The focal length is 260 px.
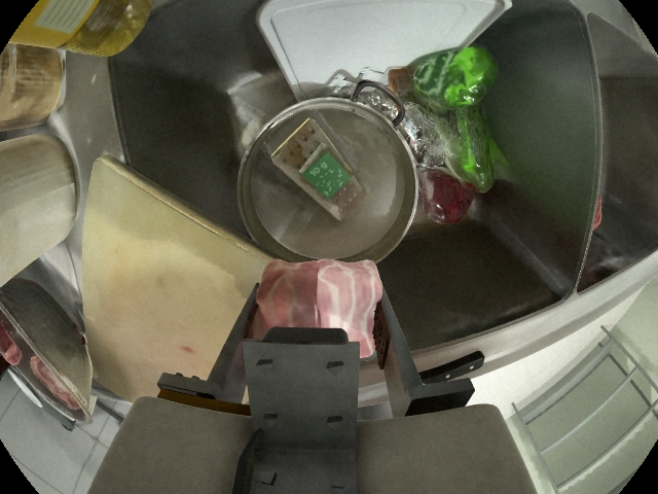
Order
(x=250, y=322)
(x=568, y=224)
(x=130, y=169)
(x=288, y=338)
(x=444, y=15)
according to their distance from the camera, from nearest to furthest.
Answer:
1. (x=288, y=338)
2. (x=250, y=322)
3. (x=130, y=169)
4. (x=444, y=15)
5. (x=568, y=224)

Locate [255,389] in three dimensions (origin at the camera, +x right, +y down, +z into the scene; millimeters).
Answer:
(-18, 35, 56)

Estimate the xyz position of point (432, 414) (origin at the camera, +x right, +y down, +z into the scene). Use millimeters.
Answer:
(34, 55, 69)

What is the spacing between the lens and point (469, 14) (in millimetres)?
179

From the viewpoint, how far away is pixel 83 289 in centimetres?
19.0

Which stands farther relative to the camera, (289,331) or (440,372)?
(440,372)

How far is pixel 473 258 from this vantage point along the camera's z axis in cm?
39.6

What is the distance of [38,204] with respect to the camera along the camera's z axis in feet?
0.368

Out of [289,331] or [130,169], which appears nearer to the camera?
[289,331]

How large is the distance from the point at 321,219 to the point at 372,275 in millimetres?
262

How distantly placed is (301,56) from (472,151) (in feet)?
0.880

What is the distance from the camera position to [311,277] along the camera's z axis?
0.471ft

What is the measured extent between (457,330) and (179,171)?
0.371 metres

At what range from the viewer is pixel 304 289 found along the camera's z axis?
5.52 inches

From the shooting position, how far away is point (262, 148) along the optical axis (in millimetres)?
346

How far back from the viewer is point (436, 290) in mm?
350

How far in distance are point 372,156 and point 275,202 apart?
158 mm
